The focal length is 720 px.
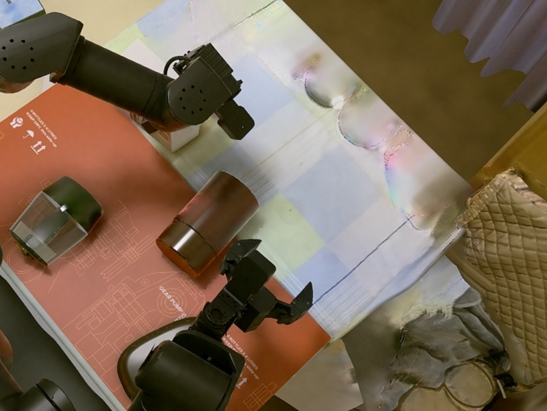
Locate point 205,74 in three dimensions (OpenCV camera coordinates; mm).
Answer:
(-104, -199, 1100)

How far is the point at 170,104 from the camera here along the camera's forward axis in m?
1.074

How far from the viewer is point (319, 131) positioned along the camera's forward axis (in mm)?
1513

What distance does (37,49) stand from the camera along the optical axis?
0.987 metres

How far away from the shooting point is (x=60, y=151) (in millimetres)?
1438

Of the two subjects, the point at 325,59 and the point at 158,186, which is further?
the point at 325,59

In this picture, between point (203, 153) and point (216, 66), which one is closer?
point (216, 66)

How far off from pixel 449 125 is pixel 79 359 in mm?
1527

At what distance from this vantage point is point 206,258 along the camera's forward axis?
1315 millimetres

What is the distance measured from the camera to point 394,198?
148.0cm

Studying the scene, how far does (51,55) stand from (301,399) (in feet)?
2.763

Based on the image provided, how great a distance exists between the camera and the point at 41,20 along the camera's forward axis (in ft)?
3.258

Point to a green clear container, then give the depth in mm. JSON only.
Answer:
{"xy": [43, 232], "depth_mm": 1304}

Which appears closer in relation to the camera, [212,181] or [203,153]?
[212,181]

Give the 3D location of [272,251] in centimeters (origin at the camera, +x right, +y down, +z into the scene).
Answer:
(-0.1, 9.0, 141.8)

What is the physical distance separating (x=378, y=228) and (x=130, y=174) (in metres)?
0.509

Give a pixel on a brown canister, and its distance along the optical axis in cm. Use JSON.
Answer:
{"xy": [224, 205], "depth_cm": 132.4}

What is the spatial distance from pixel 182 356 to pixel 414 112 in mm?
1617

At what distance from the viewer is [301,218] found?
1.448 metres
